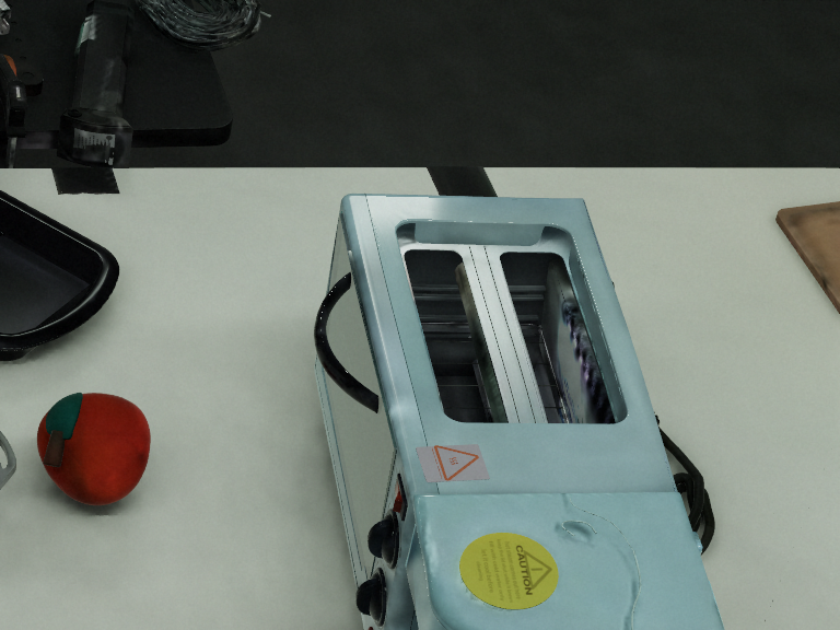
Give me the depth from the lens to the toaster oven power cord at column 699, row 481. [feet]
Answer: 6.7 feet
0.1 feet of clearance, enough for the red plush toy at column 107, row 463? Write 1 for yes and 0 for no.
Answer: 0
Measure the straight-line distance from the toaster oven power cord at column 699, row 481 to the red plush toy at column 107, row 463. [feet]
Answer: 1.5 feet
